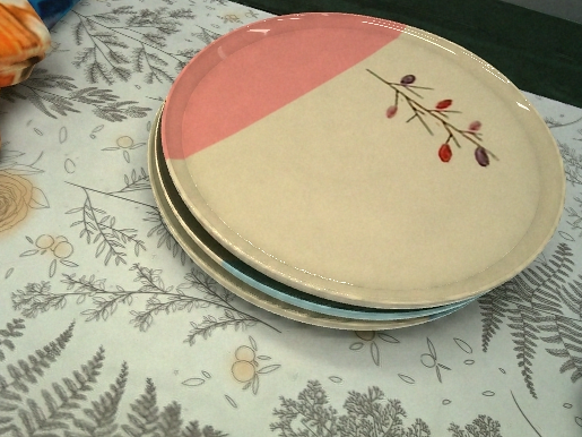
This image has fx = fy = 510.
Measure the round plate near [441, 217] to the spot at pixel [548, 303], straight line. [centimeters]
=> About 7.9 cm
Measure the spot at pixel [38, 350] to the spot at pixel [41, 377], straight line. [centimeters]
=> About 1.2 cm
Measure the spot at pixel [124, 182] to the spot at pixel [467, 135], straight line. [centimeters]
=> About 19.0 cm
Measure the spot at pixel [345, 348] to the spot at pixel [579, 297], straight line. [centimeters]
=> About 13.5 cm
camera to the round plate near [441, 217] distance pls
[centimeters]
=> About 24.9 cm
